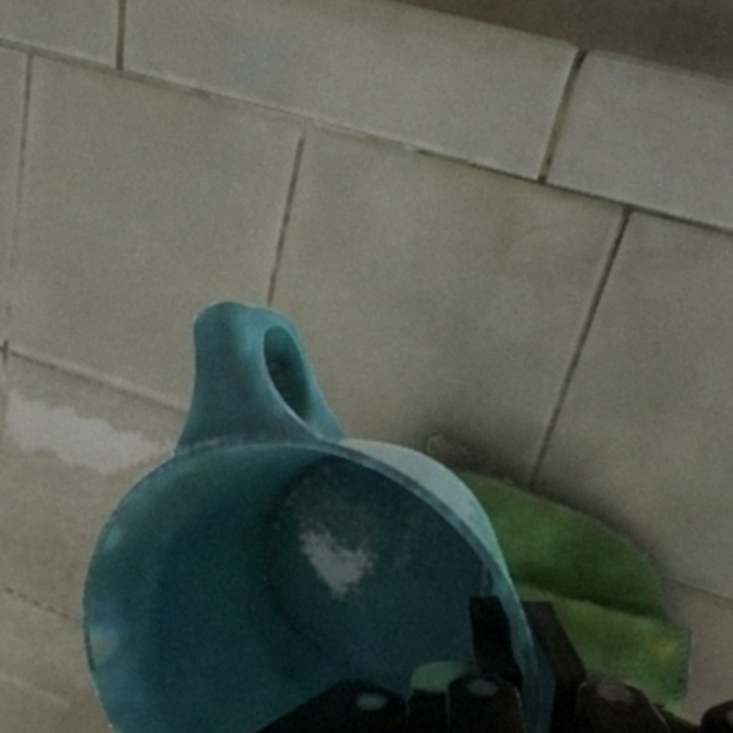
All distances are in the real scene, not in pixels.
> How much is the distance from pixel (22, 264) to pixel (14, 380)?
1.9 inches
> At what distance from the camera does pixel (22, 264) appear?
12.6 inches
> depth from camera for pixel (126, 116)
11.8 inches
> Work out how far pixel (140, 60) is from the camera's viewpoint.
11.6 inches
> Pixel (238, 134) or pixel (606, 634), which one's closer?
Pixel (606, 634)
